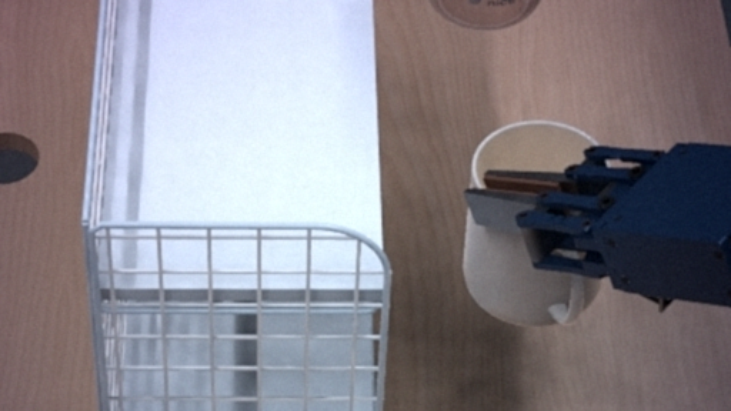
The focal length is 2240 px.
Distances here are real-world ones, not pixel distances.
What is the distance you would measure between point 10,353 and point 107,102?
22.5 centimetres

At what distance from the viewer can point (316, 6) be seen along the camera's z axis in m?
1.275

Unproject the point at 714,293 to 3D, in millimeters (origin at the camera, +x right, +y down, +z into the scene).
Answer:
(171, 43, 1094)

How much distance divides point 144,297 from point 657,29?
57.0cm

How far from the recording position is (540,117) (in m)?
1.510

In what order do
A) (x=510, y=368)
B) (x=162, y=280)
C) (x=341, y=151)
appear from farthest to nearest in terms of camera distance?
(x=510, y=368) → (x=341, y=151) → (x=162, y=280)

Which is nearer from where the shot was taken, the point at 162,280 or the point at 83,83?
the point at 162,280

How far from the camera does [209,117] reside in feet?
3.973

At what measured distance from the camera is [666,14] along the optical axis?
158.4 centimetres

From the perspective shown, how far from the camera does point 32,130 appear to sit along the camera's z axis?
148.5 cm

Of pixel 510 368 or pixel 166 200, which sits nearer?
pixel 166 200

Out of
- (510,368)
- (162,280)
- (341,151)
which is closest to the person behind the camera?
(162,280)

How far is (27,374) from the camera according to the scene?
1.345m

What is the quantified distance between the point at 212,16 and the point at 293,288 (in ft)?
0.683

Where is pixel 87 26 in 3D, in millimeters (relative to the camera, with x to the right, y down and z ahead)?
(-193, -125, 1556)

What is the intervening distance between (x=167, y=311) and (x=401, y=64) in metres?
0.451

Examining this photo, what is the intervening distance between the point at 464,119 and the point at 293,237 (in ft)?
1.402

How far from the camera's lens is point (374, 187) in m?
1.180

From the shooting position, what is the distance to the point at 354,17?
49.98 inches

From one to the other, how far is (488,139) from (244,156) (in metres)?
0.152

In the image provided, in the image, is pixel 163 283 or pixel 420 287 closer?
pixel 163 283

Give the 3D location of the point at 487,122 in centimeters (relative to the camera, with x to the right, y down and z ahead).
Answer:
(8.2, -5.6, 150.5)

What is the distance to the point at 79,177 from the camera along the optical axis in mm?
1458
